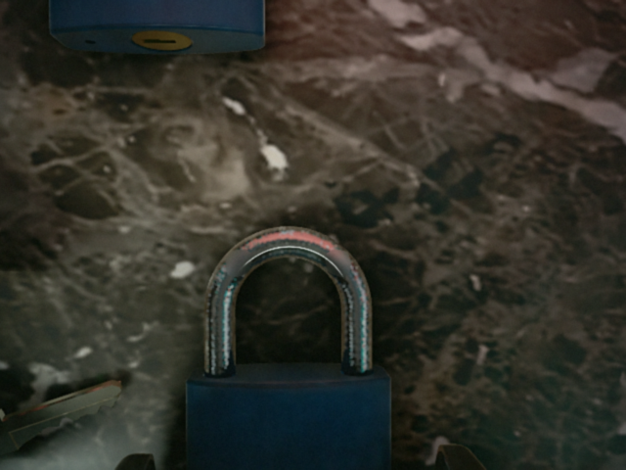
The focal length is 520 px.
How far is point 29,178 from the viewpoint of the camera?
0.330 ft

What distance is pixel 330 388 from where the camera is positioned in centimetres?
9.1

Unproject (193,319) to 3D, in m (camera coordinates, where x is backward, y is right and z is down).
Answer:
(-0.104, -0.024, 0.017)

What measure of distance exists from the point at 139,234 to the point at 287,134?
1.40 inches

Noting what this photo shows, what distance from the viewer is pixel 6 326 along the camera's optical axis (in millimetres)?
101

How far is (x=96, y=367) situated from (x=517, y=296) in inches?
3.42

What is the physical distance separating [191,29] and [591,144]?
8.3cm

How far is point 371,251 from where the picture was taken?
10.6 cm

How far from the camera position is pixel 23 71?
10.0 centimetres

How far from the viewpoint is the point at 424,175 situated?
10.7 cm

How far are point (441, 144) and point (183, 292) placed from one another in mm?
60

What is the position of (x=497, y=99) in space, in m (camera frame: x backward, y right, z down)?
(-0.107, 0.038, -0.028)

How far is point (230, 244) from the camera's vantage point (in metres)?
0.104

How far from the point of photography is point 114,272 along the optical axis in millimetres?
102
